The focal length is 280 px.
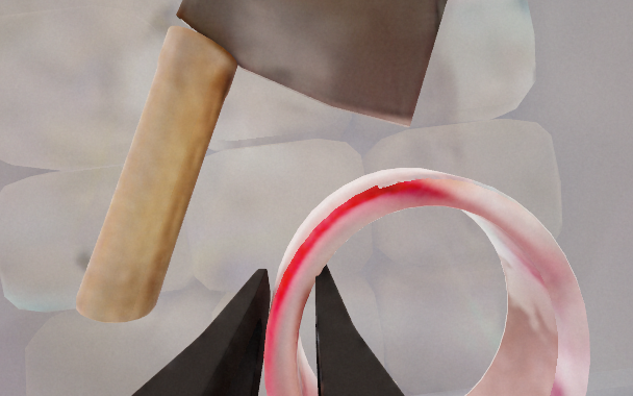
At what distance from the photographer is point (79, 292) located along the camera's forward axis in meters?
0.104

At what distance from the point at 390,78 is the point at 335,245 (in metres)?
0.086

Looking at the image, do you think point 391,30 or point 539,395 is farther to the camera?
point 391,30

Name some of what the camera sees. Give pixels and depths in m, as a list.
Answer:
- tape roll (554, 344): 0.081 m
- cleaver knife (376, 76): 0.126 m

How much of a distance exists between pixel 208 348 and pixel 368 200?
0.179 feet

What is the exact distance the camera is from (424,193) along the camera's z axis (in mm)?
83

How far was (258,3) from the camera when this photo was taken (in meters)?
0.126

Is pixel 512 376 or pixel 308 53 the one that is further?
pixel 308 53

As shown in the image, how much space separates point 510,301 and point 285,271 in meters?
0.082

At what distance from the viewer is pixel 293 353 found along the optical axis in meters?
0.078

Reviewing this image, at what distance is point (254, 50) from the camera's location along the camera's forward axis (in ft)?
0.414

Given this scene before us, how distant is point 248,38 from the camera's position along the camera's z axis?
12.6cm

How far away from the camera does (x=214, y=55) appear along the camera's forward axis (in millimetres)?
105

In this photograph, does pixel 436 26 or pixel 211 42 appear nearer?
pixel 211 42

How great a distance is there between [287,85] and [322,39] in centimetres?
2.7

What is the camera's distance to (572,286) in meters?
0.081

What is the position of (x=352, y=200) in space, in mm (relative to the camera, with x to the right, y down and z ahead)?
(11, 1, 83)

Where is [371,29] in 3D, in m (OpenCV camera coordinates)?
(0.025, -0.077, 0.126)
